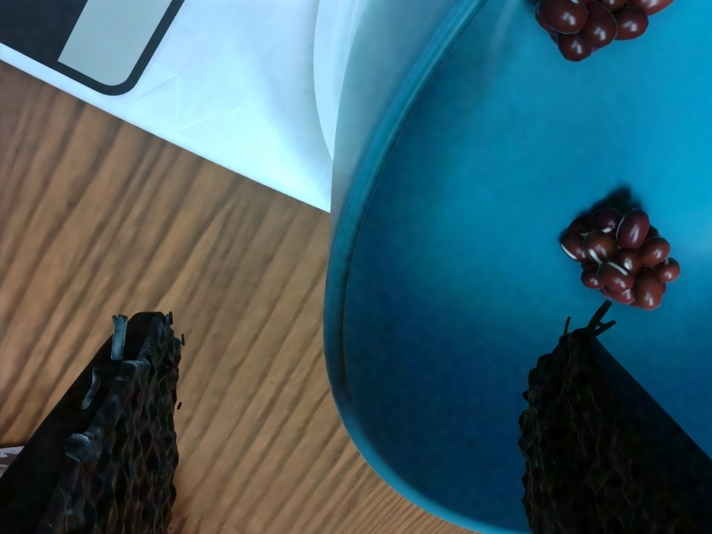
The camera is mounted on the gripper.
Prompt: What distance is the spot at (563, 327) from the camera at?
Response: Close to 19.8 cm.

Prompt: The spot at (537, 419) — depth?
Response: It's about 10.0 cm away.

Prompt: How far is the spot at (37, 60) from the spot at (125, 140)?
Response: 4.2 cm

